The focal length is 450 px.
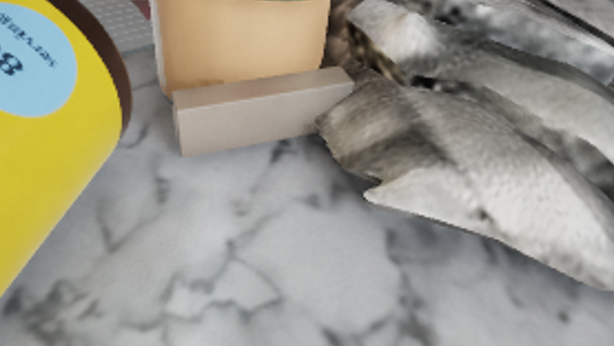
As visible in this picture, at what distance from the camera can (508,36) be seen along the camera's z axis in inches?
6.93

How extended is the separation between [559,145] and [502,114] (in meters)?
0.021

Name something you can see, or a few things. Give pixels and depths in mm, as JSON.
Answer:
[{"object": "wooden block", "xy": [224, 127], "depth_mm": 178}]

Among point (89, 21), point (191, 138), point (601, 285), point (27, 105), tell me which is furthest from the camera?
point (191, 138)

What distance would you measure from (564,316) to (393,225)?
5.5cm

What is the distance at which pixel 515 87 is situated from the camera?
16.9 centimetres

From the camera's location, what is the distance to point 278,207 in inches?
6.61

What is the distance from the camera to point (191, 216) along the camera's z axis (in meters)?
0.161

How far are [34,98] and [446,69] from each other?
143 millimetres

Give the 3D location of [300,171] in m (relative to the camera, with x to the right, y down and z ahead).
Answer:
(-0.003, -0.002, 0.182)

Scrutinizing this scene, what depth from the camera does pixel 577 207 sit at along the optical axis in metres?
0.158

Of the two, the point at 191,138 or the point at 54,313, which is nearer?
the point at 54,313

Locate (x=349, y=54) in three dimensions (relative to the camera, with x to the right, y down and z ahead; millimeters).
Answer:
(19, -56, 205)

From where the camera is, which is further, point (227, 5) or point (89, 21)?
point (227, 5)

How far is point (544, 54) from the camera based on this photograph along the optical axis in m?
0.175

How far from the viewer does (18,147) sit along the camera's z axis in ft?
0.331

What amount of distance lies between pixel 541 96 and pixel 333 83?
7.6 centimetres

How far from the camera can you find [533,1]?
0.181 metres
